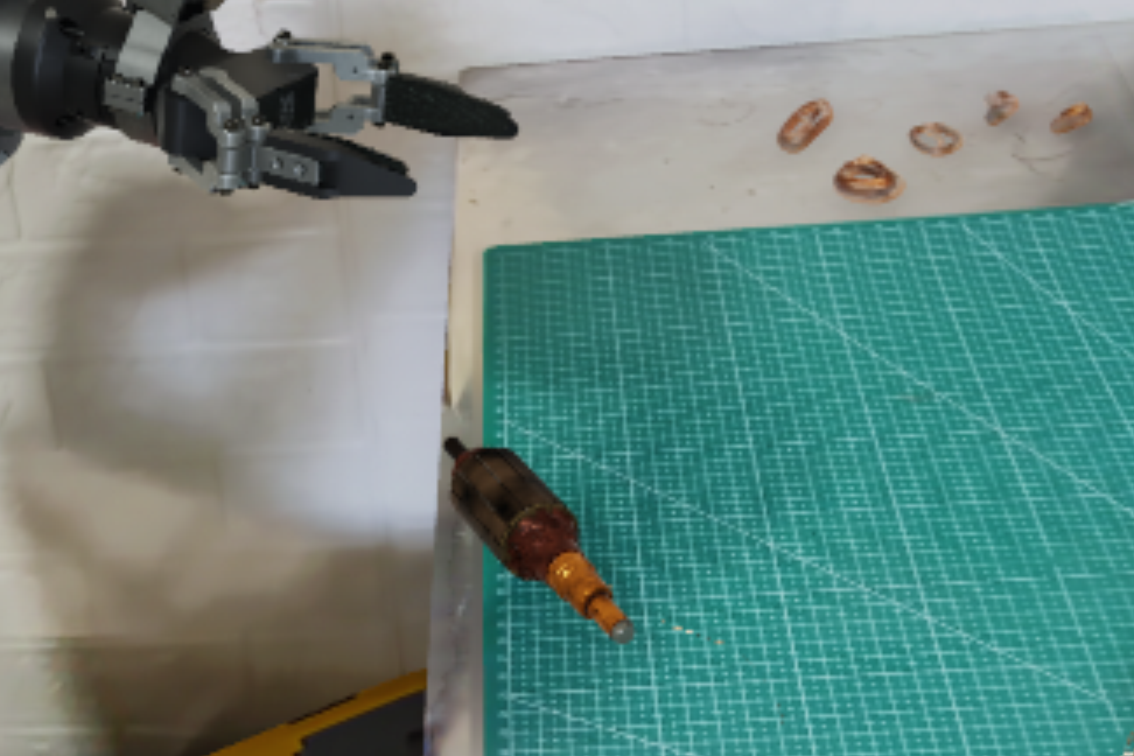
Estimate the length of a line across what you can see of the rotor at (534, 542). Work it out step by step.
True size ~ 3.2 cm
Endpoints: (508, 569), (569, 508)
Apparent size = sqrt((569 - 508)**2 + (569 - 508)**2) = 86 px
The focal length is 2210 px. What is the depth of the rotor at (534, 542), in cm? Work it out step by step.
Depth = focal length * true size / apparent size = 2210 * 3.2 / 86 = 82.2 cm
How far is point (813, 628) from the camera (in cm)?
78.7
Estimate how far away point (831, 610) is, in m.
0.795
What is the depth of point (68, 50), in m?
0.903
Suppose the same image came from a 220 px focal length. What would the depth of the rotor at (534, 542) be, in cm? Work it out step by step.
Depth = focal length * true size / apparent size = 220 * 3.2 / 86 = 8.2 cm
